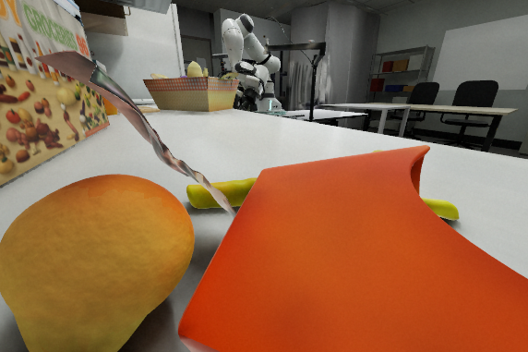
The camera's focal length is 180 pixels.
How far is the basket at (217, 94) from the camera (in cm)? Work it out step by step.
Real size: about 28.9 cm
Edges: (149, 92), (236, 91)
Apparent size = sqrt((236 - 149)^2 + (92 - 91)^2) = 87 px
Distance = focal length * real size / apparent size = 180 * 28.9 / 87 = 59.8 cm
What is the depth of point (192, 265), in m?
0.065
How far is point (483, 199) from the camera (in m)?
0.106
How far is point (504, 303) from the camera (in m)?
0.024
